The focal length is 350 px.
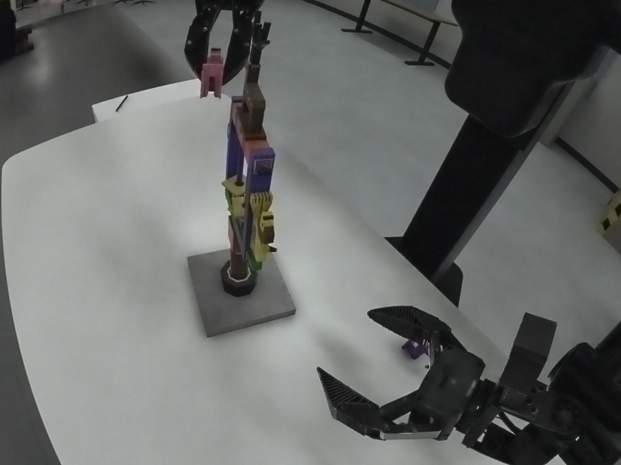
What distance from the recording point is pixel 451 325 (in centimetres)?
49.6

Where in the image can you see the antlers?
(260, 45)

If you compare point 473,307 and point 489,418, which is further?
point 473,307

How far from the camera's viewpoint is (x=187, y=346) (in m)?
0.404

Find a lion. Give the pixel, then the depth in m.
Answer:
[260,242], 0.297 m

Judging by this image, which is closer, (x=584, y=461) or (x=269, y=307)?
(x=584, y=461)

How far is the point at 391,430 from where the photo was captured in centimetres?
26.3

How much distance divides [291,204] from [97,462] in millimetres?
500

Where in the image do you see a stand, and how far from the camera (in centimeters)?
[275,301], 45.7 centimeters

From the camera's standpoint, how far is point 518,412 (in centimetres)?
21.5

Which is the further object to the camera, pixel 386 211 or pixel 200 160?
pixel 386 211

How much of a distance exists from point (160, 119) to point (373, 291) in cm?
62.1

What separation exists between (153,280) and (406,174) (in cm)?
197.6

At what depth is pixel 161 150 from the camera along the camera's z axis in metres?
0.664

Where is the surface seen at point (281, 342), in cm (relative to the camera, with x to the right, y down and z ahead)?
(-4.1, 14.1, 43.3)

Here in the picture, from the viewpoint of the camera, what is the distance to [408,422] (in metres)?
0.293

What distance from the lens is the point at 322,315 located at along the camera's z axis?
0.472 metres

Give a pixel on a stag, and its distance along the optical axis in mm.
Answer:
(252, 126), 275 mm

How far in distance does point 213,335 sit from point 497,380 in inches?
16.35

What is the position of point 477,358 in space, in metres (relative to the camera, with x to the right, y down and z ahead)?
(0.162, 0.123, 0.295)

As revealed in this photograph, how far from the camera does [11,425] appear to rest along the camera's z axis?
31.34 inches
